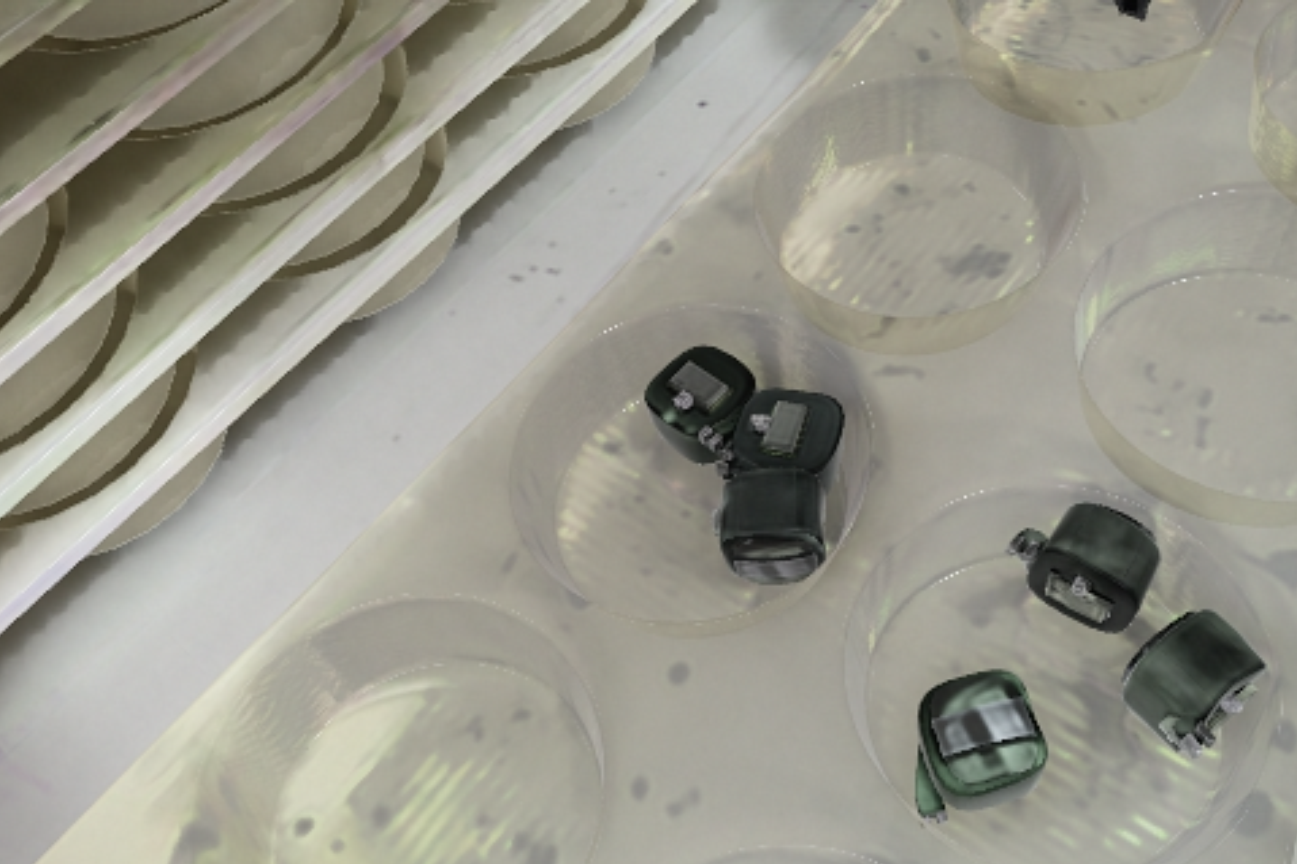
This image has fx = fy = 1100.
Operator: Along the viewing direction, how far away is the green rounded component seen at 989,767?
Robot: 25.9 cm.
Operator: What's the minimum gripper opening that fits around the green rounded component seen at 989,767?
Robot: 3.1 cm.
